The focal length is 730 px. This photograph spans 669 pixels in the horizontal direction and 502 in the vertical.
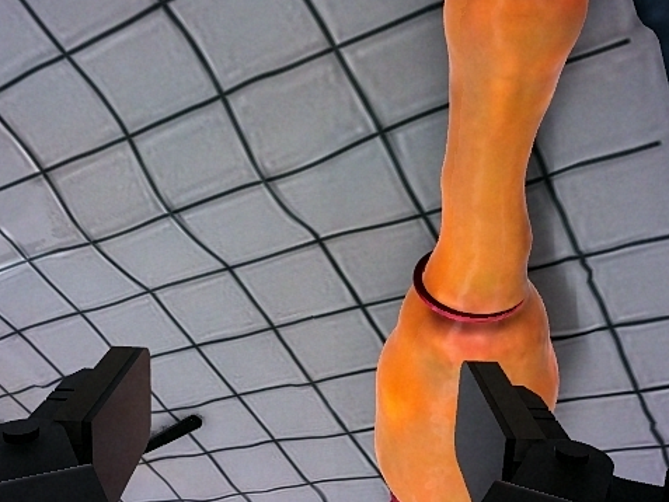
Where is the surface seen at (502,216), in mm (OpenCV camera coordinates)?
(53, -11, 230)

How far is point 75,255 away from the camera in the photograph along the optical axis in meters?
0.331

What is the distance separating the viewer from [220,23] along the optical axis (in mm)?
247

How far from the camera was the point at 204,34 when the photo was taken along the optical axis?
251 mm

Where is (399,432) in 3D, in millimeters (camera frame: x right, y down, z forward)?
(25, 69, 279)

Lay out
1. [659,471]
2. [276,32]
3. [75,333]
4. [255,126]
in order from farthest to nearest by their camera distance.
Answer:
[75,333] → [659,471] → [255,126] → [276,32]

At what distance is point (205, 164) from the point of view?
0.923ft

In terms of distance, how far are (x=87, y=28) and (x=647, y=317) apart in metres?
0.234

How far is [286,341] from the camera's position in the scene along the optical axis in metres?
0.342

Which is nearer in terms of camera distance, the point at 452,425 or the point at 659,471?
the point at 452,425

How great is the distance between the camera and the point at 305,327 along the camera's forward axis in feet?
1.093

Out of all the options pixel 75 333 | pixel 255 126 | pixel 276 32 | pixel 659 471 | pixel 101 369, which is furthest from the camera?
pixel 75 333

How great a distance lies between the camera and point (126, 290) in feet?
1.129

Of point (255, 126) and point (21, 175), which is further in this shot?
point (21, 175)

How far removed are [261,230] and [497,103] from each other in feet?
0.413

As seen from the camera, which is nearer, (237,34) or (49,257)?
(237,34)

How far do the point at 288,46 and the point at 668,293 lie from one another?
0.545ft

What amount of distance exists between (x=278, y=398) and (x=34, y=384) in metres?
0.148

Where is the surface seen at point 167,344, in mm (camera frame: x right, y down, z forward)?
(-83, 46, 364)

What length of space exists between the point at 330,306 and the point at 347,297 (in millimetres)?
10

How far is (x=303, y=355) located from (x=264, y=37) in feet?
0.514

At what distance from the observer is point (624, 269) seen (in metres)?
0.271

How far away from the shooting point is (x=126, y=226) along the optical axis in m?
0.308
